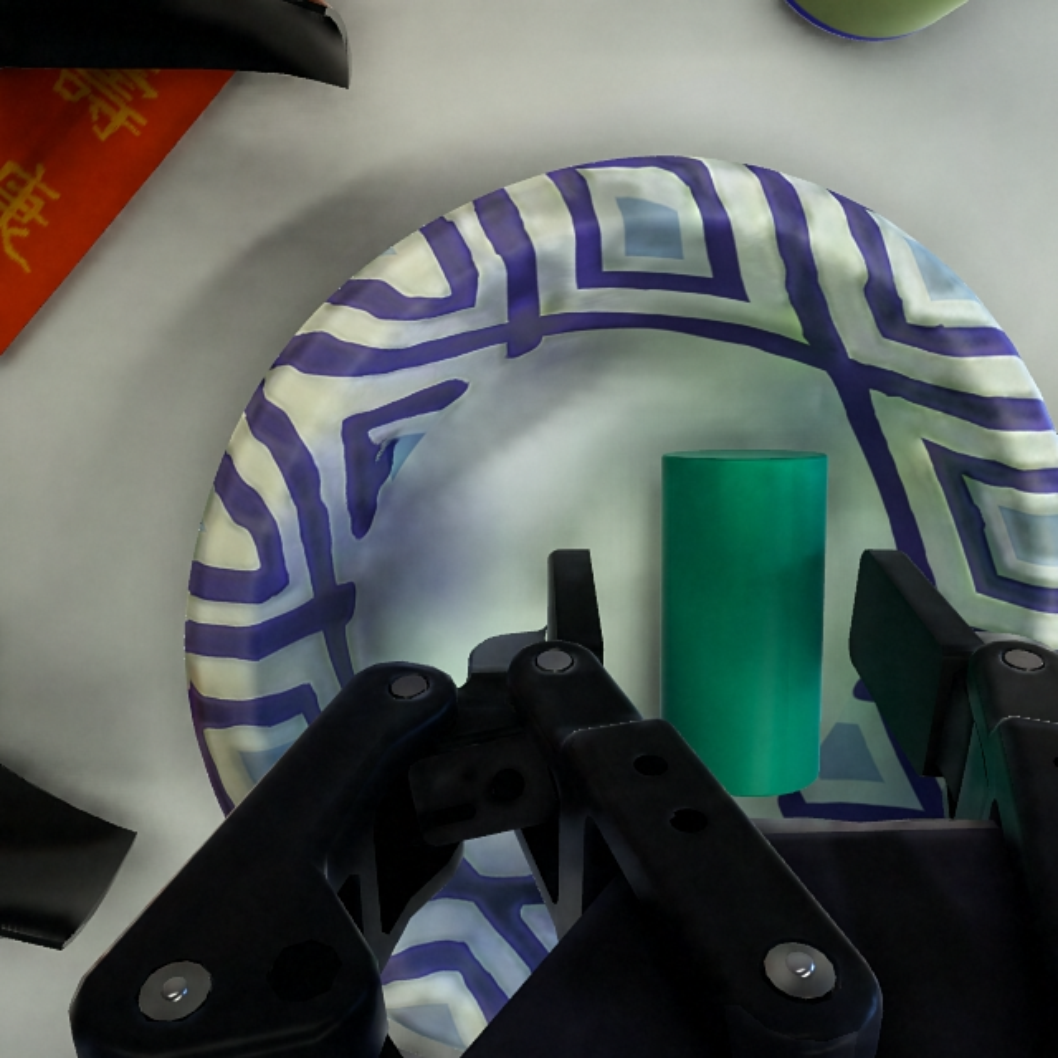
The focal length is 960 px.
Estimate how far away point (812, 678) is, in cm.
16.9
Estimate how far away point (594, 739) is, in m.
0.099
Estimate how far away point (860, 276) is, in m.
0.151
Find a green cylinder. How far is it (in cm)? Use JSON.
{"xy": [746, 577], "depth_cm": 16.2}
